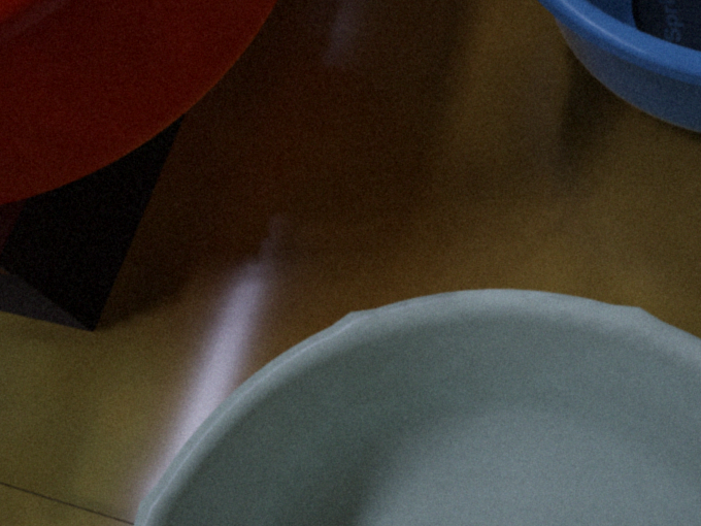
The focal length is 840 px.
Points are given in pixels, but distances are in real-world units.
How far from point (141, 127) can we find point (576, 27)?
239 mm

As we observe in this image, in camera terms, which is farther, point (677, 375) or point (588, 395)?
point (588, 395)

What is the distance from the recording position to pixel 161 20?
401 millimetres

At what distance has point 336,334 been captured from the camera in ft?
1.336

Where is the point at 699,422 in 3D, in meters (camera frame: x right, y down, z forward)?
(0.162, 0.074, 0.395)

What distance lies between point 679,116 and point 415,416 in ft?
0.791

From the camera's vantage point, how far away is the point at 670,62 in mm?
430

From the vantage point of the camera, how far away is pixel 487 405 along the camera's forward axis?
471 millimetres

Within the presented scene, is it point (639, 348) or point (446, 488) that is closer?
point (639, 348)

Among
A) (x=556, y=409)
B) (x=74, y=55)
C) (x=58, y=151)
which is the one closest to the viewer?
(x=74, y=55)

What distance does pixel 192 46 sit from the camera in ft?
1.414

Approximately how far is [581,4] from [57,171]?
293mm

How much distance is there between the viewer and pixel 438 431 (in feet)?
1.585

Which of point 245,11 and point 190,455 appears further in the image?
point 245,11

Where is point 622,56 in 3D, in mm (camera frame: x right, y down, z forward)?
(142, -108, 446)

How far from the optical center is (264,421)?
0.415 m

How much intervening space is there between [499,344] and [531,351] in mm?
16

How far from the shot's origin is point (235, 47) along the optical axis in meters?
0.463

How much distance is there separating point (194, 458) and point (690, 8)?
45.5 cm

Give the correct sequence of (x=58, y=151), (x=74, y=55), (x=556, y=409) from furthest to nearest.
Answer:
(x=556, y=409) > (x=58, y=151) > (x=74, y=55)

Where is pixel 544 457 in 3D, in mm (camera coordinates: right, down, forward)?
(109, 109, 476)

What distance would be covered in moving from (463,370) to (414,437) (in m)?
0.065

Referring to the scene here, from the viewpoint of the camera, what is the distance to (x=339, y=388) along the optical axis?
1.411ft
